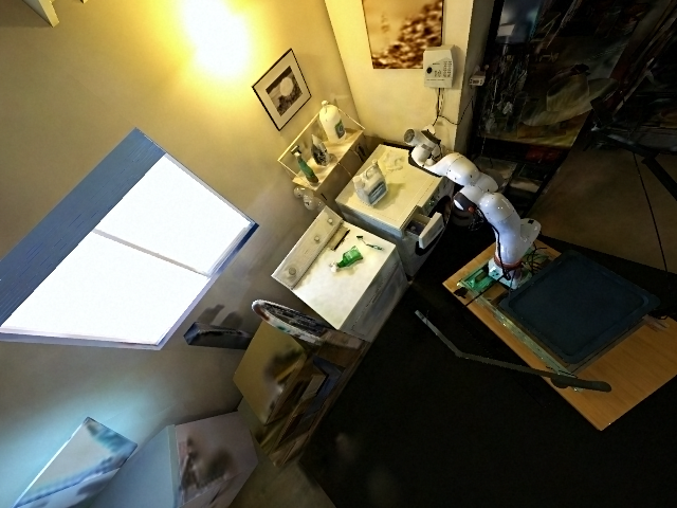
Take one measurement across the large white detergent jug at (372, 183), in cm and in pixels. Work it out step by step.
Real size ≈ 24.9 cm
Edges: (358, 198), (382, 174)
Size in the image = √((382 − 358)² + (198 − 174)²) = 34 px
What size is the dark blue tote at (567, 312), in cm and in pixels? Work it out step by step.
Real size ≈ 47.8 cm
Edges: (535, 338), (617, 274)
Size in the image = √((617 − 535)² + (338 − 274)²) = 104 px
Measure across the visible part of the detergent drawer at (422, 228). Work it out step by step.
Real size ≈ 23.8 cm
Edges: (414, 239), (436, 211)
Size in the image = √((436 − 414)² + (239 − 211)²) = 36 px
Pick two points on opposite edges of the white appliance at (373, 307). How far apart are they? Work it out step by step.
Real size ≈ 64.1 cm
Edges: (358, 332), (400, 268)
Size in the image = √((400 − 358)² + (332 − 268)²) = 77 px
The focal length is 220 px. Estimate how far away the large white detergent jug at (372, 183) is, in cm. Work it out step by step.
Distance from the camera = focal length × real size / size in the image = 220 × 24.9 / 34 = 161.1 cm
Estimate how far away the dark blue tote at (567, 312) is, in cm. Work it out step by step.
Distance from the camera = focal length × real size / size in the image = 220 × 47.8 / 104 = 101.1 cm
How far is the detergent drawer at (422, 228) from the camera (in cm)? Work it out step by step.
Distance from the camera = focal length × real size / size in the image = 220 × 23.8 / 36 = 145.4 cm
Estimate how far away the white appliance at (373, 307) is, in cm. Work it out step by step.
Distance from the camera = focal length × real size / size in the image = 220 × 64.1 / 77 = 183.1 cm
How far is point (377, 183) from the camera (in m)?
1.554
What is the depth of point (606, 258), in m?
1.821
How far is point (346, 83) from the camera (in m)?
1.752
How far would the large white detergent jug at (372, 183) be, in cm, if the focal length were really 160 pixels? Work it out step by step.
Distance from the camera = focal length × real size / size in the image = 160 × 24.9 / 34 = 117.2 cm
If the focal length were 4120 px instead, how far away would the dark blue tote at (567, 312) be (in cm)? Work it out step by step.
Distance from the camera = focal length × real size / size in the image = 4120 × 47.8 / 104 = 1893.6 cm
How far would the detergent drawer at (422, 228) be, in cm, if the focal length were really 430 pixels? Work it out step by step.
Distance from the camera = focal length × real size / size in the image = 430 × 23.8 / 36 = 284.3 cm
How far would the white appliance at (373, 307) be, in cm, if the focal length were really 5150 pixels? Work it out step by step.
Distance from the camera = focal length × real size / size in the image = 5150 × 64.1 / 77 = 4287.2 cm
